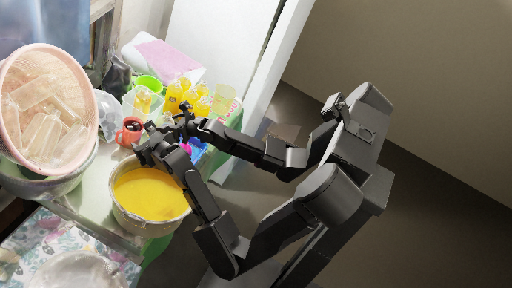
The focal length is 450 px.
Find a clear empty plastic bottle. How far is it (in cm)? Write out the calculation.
Pixel: (66, 151)
Endpoints: (51, 166), (86, 128)
Span in the image = √((86 - 51)² + (166 - 128)²) = 52 px
Actual span ≈ 16.1 cm
Depth = focal length × actual span / span in the image = 450 × 16.1 / 52 = 139.3 cm
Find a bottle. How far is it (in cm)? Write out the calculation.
Pixel: (48, 81)
Endpoints: (14, 103), (62, 76)
Span in the image = √((62 - 14)² + (103 - 76)²) = 55 px
Actual span ≈ 16.2 cm
Depth = focal length × actual span / span in the image = 450 × 16.2 / 55 = 132.5 cm
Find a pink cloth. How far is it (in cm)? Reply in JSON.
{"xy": [181, 63], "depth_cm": 187.6}
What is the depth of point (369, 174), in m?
1.075
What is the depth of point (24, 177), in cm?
144.2
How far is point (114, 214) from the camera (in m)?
1.437
